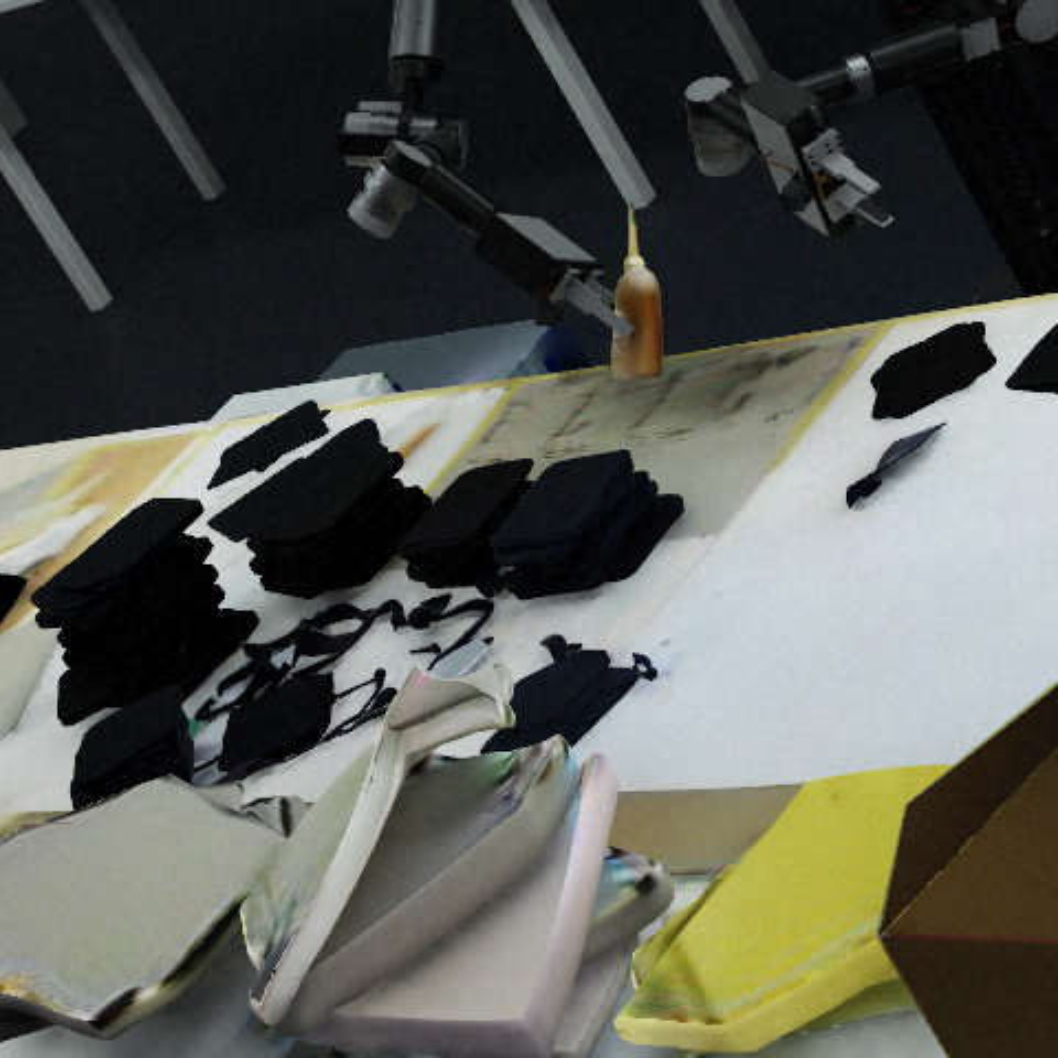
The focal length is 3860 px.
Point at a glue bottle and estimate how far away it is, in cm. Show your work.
Location: (646, 340)
Edge pixels: (637, 267), (637, 378)
Apparent size = 378 - 267 = 111 px
Real size: about 11.1 cm
Depth = focal length * real size / apparent size = 3860 * 11.1 / 111 = 386.0 cm
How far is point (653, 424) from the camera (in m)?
3.949
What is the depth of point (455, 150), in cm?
418.4
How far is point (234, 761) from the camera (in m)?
3.760
